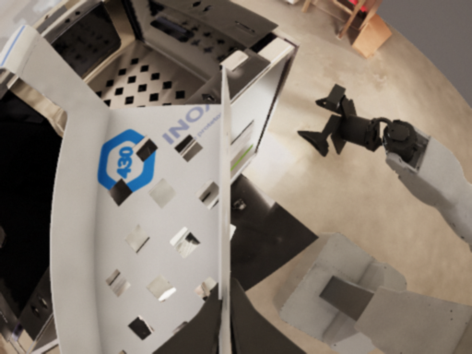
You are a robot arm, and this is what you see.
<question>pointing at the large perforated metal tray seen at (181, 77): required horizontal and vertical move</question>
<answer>7.3 centimeters left, then 13.5 centimeters up</answer>
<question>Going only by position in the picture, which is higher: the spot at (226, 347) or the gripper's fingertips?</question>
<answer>the gripper's fingertips</answer>
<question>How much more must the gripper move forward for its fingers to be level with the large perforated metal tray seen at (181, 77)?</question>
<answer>28.1 centimeters</answer>
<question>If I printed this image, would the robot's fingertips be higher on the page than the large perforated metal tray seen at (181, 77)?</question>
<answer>no</answer>
